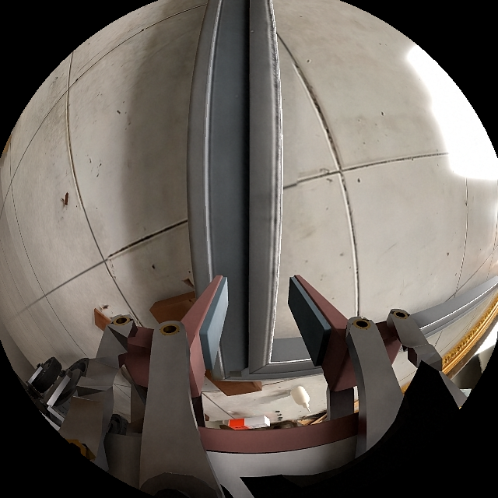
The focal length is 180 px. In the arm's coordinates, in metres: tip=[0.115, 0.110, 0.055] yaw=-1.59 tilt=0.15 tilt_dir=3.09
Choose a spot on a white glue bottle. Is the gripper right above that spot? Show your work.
White glue bottle: at (303, 399)
Going straight down, the gripper lands at: (257, 277)
Error right in the picture: about 0.093 m
Error up in the picture: about -0.274 m
Picture right, in the arm's axes = (cos(yaw), sin(yaw)) = (cos(-1.59), sin(-1.59)) = (-0.019, -1.000)
Picture up, in the arm's axes = (-sin(yaw), cos(yaw)) = (1.000, -0.019)
Move = error right * picture right + error up * picture up = 0.093 * (-0.019, -1.000) + (-0.274) * (1.000, -0.019) = (-0.276, -0.088) m
Goal = tip + move = (0.115, 0.110) + (-0.276, -0.088) = (-0.161, 0.022) m
Length of the move = sqrt((-0.276)^2 + (-0.088)^2) = 0.290 m
Lined up (within 0.02 m)? 0.290 >= 0.02, so no
